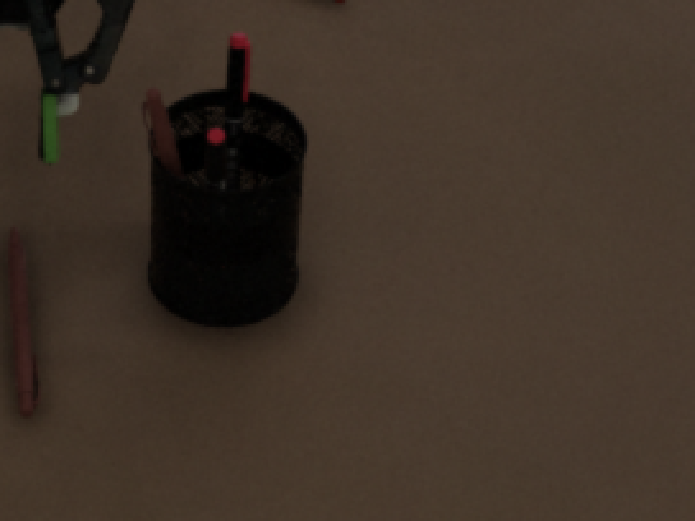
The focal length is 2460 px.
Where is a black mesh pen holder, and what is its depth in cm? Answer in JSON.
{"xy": [254, 289], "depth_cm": 131.5}
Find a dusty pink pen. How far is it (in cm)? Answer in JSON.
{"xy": [24, 358], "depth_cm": 130.7}
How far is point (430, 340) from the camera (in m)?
1.317
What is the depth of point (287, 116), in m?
1.303
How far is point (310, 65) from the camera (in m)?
1.480
